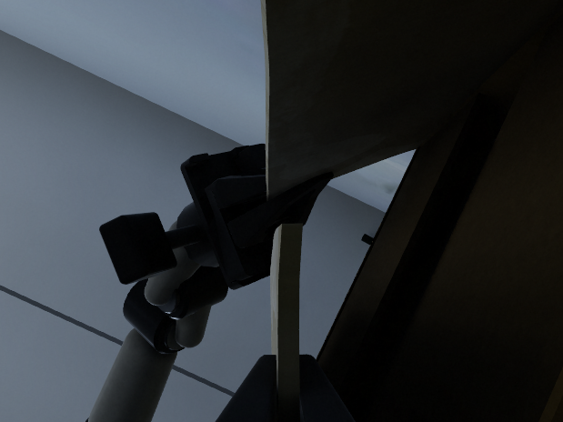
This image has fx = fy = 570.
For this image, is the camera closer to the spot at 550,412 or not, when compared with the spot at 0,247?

yes

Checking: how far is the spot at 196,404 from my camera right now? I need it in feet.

About 5.8 ft from the camera.

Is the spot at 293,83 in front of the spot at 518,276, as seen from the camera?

no

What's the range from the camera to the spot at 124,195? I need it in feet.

5.9 ft or so.

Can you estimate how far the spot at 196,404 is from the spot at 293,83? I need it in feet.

They're about 5.7 ft apart.

